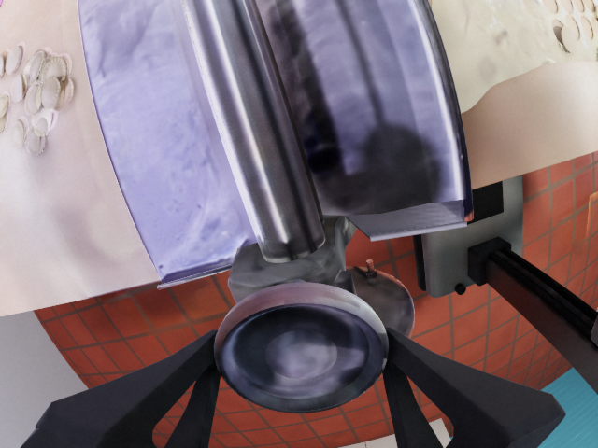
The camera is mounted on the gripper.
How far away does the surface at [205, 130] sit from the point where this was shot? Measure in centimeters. It's 19.2 centimeters away.
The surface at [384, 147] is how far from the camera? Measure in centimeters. About 17.9 centimeters.
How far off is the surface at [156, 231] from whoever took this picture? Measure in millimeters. Somewhere near 214 millimeters.
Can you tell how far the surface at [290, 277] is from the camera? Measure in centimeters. Around 15.0 centimeters.
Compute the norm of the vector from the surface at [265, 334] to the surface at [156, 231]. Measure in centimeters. Straight line: 16.5 centimeters.
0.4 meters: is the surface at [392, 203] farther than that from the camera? No.
